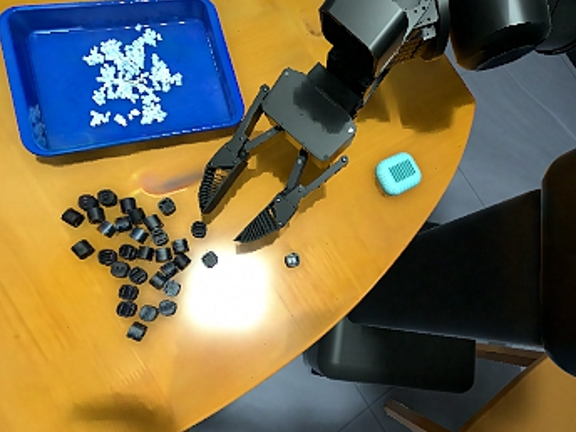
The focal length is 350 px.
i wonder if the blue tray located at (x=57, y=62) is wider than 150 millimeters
yep
